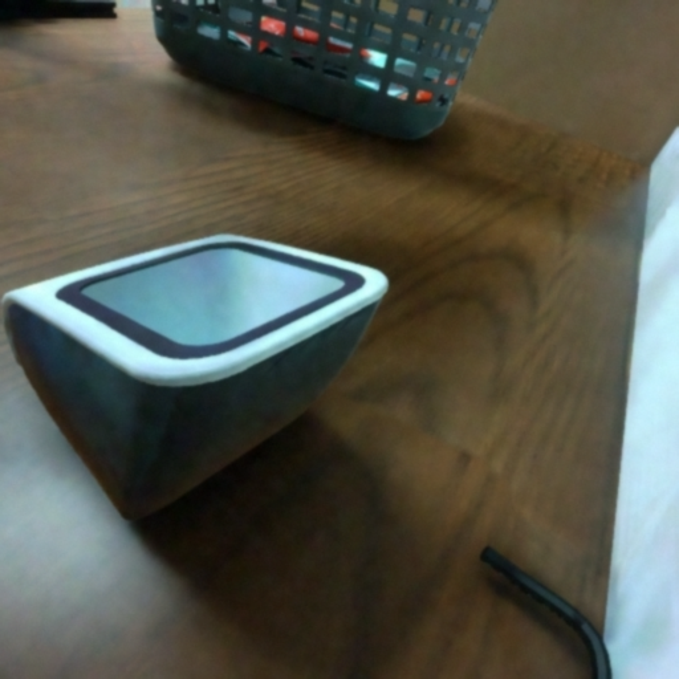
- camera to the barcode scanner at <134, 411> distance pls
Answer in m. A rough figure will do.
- The barcode scanner at <134, 411> sits about 0.12 m away.
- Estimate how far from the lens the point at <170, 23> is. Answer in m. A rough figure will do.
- Roughly 0.52 m.
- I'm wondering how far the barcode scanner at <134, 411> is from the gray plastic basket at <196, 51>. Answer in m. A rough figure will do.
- That's roughly 0.55 m.
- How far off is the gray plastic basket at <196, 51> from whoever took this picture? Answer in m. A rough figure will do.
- Its depth is about 0.54 m.
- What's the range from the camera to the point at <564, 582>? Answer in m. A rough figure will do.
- The point at <564, 582> sits about 0.19 m away.
